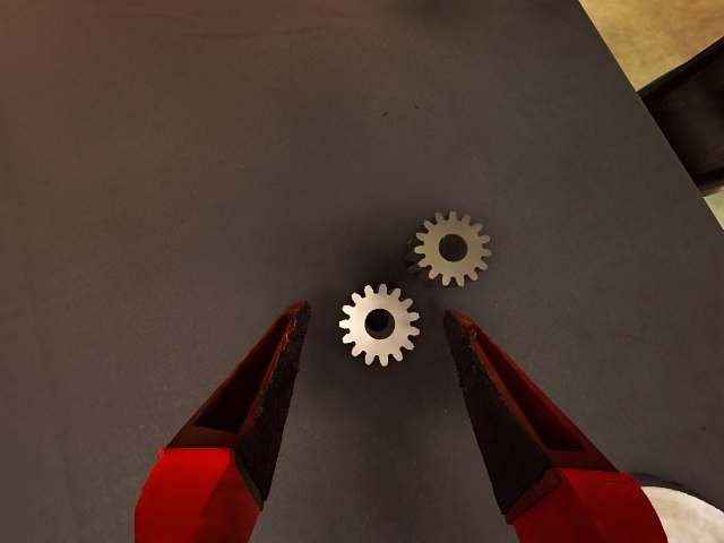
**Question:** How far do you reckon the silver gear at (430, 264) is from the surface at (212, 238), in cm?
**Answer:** 14.1

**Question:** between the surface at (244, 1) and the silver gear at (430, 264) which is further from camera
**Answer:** surface at (244, 1)

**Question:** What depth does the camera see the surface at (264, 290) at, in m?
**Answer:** 0.137

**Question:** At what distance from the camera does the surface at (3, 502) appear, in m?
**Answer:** 0.123

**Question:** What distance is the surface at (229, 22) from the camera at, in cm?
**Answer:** 16.2

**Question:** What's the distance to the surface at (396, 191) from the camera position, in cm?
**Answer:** 14.4

